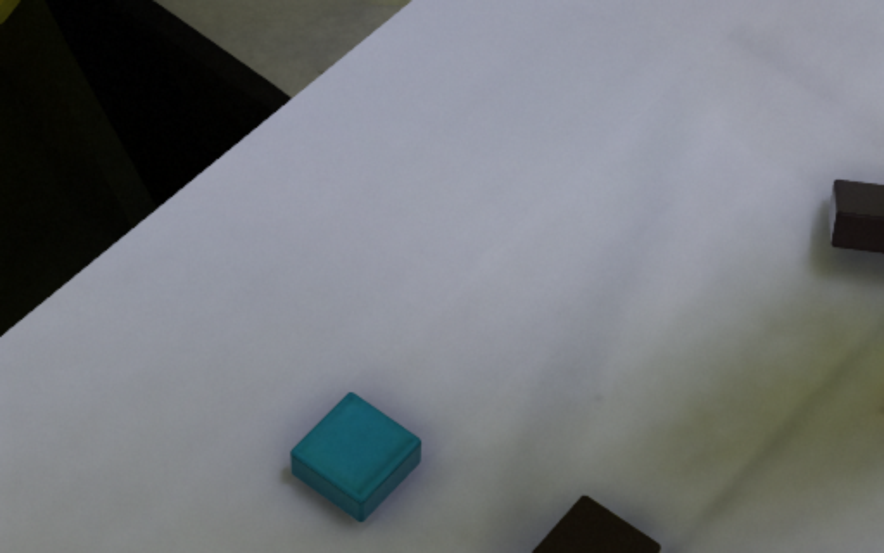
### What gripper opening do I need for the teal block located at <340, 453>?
~3.1 centimeters

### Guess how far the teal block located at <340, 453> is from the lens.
~76.8 centimeters

